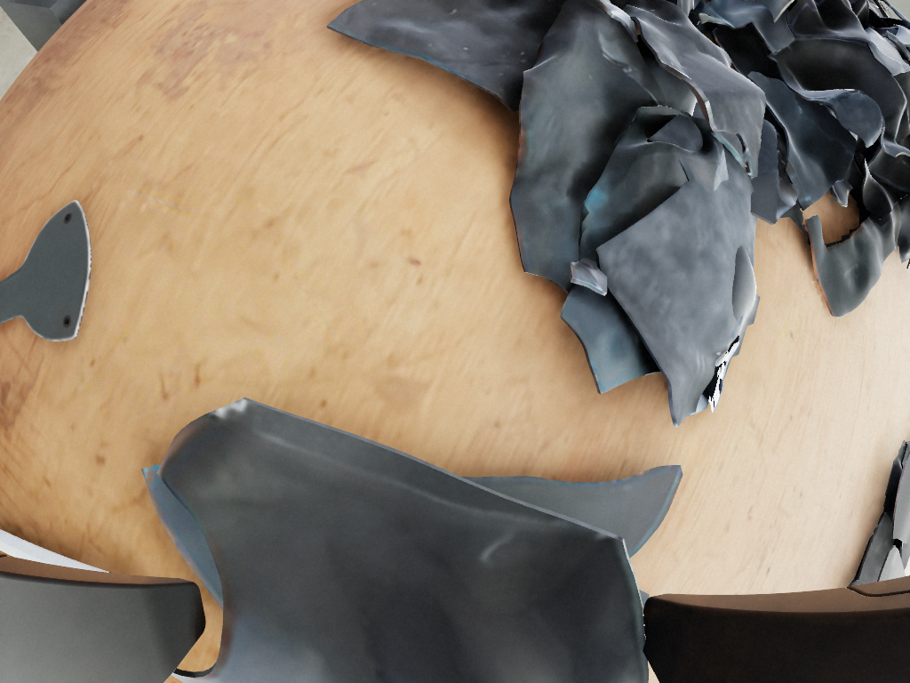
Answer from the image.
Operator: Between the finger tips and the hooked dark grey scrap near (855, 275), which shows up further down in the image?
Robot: The finger tips.
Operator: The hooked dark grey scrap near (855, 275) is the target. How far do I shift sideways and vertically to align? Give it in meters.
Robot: Right by 0.201 m, up by 0.089 m.
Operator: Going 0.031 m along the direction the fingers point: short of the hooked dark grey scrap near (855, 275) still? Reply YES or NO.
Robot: YES.
